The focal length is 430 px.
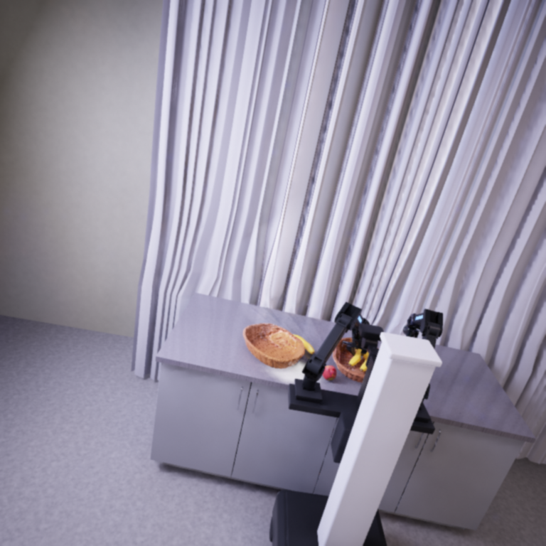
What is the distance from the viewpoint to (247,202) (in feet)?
8.478

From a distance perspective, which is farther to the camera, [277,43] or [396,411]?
[277,43]

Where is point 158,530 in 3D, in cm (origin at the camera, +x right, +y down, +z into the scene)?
(-57.1, 127.9, 213.3)

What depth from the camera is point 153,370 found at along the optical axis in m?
3.079

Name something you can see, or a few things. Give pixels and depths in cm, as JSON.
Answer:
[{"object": "brown wicker basket", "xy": [271, 357], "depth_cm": 213.8}]

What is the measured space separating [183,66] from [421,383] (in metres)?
2.036

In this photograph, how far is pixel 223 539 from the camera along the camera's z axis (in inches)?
84.69

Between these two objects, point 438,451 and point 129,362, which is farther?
point 129,362

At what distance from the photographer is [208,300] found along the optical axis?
2740 millimetres

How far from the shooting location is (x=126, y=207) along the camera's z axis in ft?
10.383

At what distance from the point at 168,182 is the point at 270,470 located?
5.771 feet

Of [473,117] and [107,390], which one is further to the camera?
[107,390]

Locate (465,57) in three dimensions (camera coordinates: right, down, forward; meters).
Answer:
(0.984, -1.104, 2.193)

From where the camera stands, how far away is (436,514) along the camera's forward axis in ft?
7.746

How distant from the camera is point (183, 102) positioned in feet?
8.036

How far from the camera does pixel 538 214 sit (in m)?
2.445

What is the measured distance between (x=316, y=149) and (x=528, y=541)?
2591mm

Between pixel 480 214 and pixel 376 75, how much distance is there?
3.233ft
